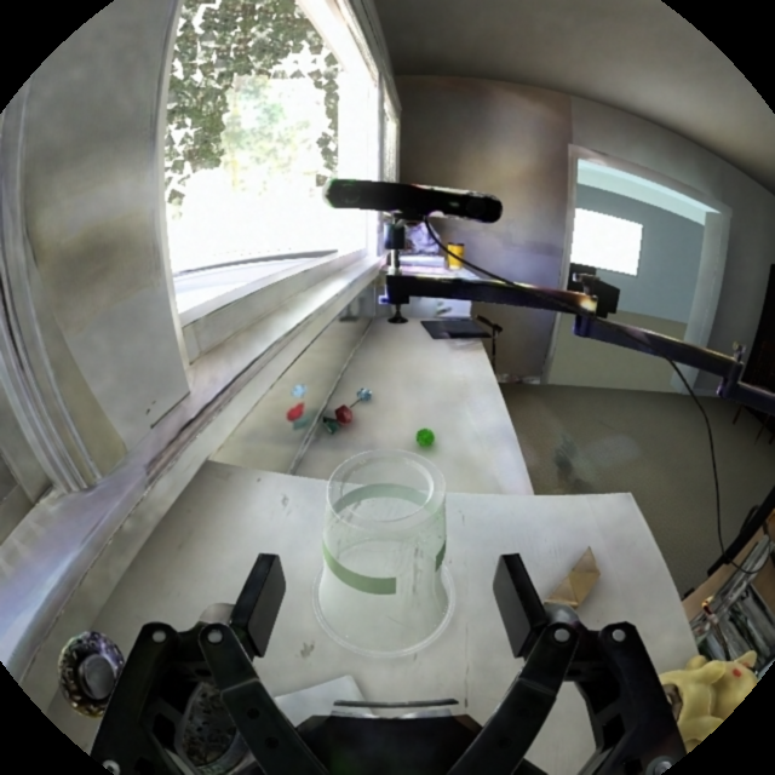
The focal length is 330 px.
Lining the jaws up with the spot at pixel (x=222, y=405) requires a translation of 0.158 m to the left and 0.011 m up.
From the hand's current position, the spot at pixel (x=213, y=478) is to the left.
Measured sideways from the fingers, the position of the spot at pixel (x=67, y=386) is 0.206 m to the left.
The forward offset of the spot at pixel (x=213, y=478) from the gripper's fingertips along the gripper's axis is 0.145 m.
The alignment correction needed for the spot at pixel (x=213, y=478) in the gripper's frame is 0.170 m to the left and 0.058 m down.
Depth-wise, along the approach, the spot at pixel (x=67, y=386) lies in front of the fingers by 0.031 m.
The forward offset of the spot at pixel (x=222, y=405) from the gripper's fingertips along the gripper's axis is 0.168 m.
